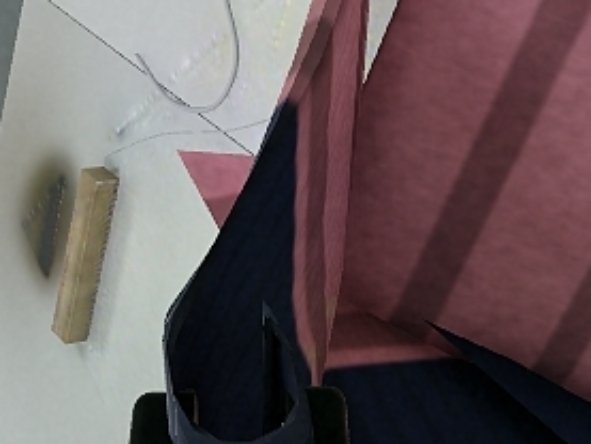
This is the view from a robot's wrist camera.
1. Given the pink striped garment at [493, 229] and the spot at pixel [90, 37], return the one closer to the camera.
the pink striped garment at [493, 229]
2. How much is the distance from the pink striped garment at [493, 229] to the spot at pixel [37, 415]? Use mm. Write numbers in words.
one thousand two hundred seventy-six millimetres
3. how far away is the wooden bar at [82, 240] from the camera in this shot
Use mm. Write numbers in words.
one thousand two hundred eighty-four millimetres
4. Pick the nearer of the spot at pixel [37, 415] and the spot at pixel [397, 52].
the spot at pixel [397, 52]
